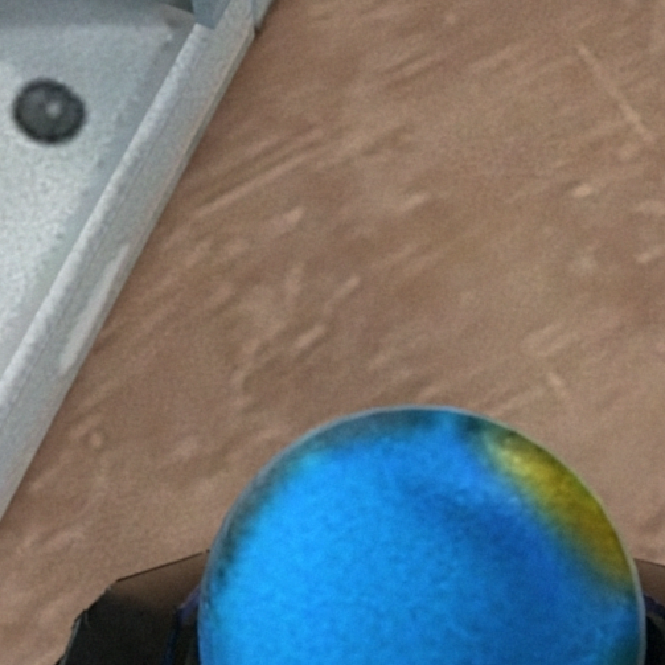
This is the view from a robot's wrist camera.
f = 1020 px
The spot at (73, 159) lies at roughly 15.9 centimetres from the camera.
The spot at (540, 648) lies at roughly 7.1 centimetres from the camera.
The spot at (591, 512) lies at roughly 7.5 centimetres from the camera.
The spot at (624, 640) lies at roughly 7.1 centimetres from the camera.
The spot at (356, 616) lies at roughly 7.2 centimetres from the camera.
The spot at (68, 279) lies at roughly 13.8 centimetres from the camera.
